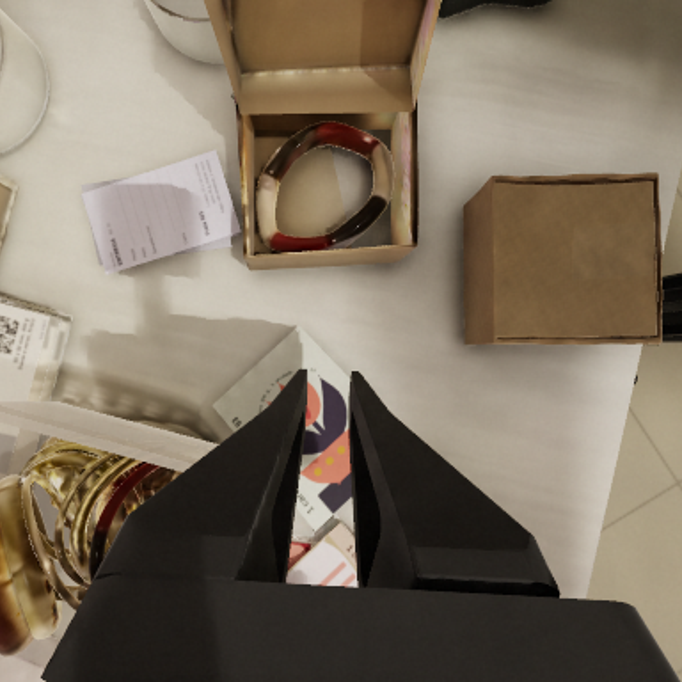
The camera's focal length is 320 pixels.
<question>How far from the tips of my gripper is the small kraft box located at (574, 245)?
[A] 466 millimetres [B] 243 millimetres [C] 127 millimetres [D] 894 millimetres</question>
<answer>[C] 127 millimetres</answer>
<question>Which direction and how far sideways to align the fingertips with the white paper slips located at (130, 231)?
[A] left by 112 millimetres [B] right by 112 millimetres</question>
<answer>[A] left by 112 millimetres</answer>
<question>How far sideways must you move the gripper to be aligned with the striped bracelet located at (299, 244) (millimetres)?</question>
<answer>Left by 17 millimetres</answer>
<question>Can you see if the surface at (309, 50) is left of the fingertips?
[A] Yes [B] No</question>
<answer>[A] Yes</answer>
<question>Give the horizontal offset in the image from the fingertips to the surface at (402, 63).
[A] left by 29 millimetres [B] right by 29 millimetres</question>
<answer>[B] right by 29 millimetres</answer>
